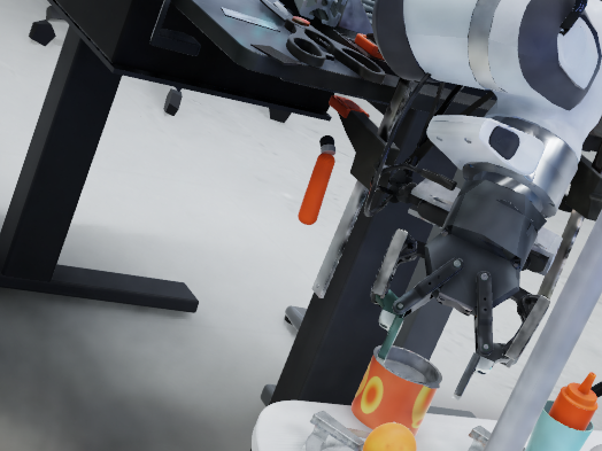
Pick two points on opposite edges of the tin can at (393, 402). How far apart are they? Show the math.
Physical size ≈ 6.3 cm
Endpoints: (359, 386), (424, 416)
Apparent size = √((424 - 359)² + (416 - 386)²) = 72 px
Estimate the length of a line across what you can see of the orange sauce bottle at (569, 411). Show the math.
Physical size ≈ 3.4 cm
Endpoints: (553, 403), (589, 422)
Apparent size = √((589 - 553)² + (422 - 403)²) = 41 px
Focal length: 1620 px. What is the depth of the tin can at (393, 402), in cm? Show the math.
Distance from the camera = focal length · physical size / apparent size = 1620 · 6.3 / 72 = 141.8 cm
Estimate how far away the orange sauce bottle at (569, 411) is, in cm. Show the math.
Distance from the camera = focal length · physical size / apparent size = 1620 · 3.4 / 41 = 134.3 cm
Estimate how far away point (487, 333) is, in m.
1.305
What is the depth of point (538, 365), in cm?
111.9
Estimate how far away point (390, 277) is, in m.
1.316
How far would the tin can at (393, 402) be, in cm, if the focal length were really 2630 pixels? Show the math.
Distance from the camera = focal length · physical size / apparent size = 2630 · 6.3 / 72 = 230.1 cm
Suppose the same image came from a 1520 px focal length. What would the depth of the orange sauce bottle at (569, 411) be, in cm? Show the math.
Distance from the camera = focal length · physical size / apparent size = 1520 · 3.4 / 41 = 126.0 cm
